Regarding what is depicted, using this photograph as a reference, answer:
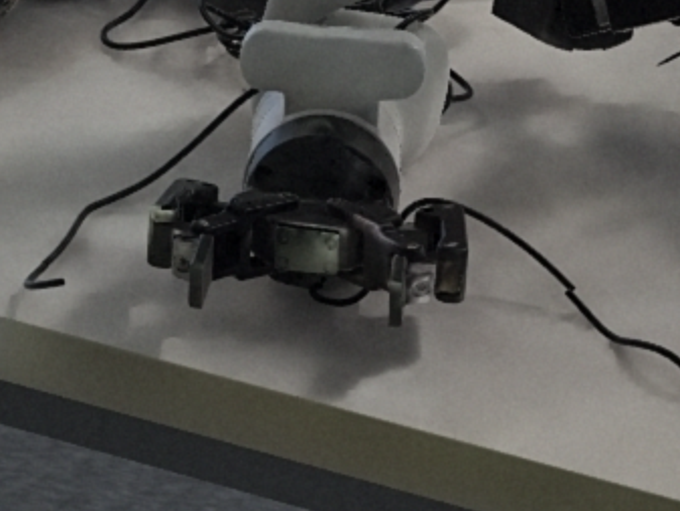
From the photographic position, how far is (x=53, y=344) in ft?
9.57

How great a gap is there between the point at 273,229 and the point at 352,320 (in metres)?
0.06

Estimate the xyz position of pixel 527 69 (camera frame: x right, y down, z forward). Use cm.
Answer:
(9.9, -9.8, 330.2)

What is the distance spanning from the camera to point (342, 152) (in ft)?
9.73

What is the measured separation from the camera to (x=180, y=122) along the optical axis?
125.34 inches

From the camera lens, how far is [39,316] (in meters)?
2.93

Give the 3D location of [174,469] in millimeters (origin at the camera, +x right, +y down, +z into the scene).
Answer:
(-78, 101, 2961)

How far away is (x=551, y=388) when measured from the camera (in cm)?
290.3

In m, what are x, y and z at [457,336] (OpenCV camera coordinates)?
(0.055, 0.038, 2.952)

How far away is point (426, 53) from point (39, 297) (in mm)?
283

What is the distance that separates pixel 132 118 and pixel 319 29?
21.3 centimetres

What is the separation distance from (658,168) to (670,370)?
0.27 metres

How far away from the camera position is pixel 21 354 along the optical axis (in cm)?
292.6

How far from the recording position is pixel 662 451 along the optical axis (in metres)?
2.85

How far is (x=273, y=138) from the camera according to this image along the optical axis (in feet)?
9.80

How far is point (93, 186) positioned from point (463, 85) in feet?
0.80

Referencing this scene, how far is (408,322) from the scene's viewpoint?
296.3cm
